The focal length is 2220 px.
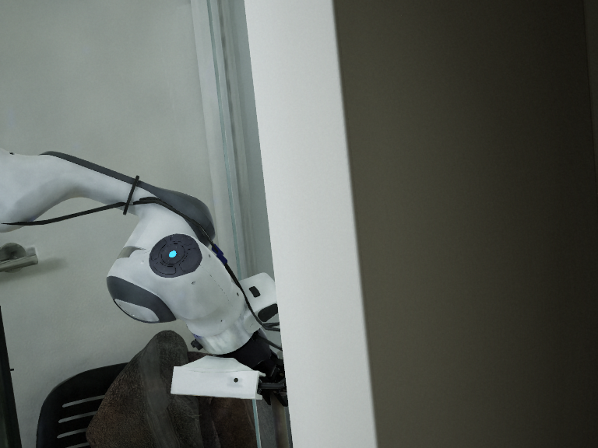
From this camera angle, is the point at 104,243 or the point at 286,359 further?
the point at 104,243

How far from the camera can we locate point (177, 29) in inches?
158.71

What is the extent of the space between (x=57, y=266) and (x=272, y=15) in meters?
2.577

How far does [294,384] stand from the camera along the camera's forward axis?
5.128 ft

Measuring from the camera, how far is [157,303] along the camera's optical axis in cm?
292.2

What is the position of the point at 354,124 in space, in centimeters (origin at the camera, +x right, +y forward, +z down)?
(3.6, 141.3, -6.3)

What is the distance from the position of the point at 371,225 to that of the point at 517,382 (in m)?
0.164

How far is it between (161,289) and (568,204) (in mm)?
1447

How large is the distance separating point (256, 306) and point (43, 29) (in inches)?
44.33

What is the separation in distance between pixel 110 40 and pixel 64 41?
0.287 ft

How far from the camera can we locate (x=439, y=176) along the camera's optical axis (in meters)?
1.448

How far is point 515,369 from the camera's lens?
4.924 feet

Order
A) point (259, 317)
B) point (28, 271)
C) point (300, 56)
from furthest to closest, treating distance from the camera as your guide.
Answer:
point (28, 271), point (259, 317), point (300, 56)

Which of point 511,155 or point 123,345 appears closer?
point 511,155

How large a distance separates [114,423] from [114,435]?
25mm

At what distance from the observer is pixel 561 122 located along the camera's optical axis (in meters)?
1.483

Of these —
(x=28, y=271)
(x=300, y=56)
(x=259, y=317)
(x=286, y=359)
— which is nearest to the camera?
(x=300, y=56)

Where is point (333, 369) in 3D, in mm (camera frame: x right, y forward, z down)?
(23, 1499, 99)

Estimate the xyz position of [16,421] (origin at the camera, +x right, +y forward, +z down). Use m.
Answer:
(-0.362, 2.844, 0.254)

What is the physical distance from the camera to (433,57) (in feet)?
4.693

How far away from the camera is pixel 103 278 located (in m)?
4.052

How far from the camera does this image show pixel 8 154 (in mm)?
2968

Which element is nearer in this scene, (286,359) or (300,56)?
(300,56)
